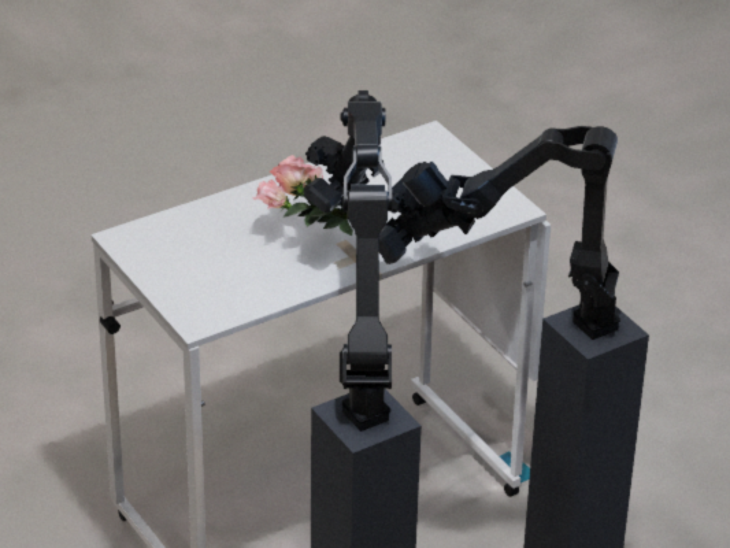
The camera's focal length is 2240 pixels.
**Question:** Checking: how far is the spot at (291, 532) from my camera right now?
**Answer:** It's roughly 474 centimetres from the lens.

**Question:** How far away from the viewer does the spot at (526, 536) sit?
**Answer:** Its depth is about 447 centimetres.

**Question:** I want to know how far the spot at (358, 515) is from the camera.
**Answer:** It's about 394 centimetres away.

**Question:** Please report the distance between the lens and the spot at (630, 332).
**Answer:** The camera is 412 centimetres from the spot at (630, 332).

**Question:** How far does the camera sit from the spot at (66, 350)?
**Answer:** The camera is 522 centimetres from the spot at (66, 350).

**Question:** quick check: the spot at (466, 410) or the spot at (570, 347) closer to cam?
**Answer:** The spot at (570, 347) is nearer the lens.

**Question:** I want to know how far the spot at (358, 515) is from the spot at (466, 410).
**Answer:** That's roughly 117 centimetres.

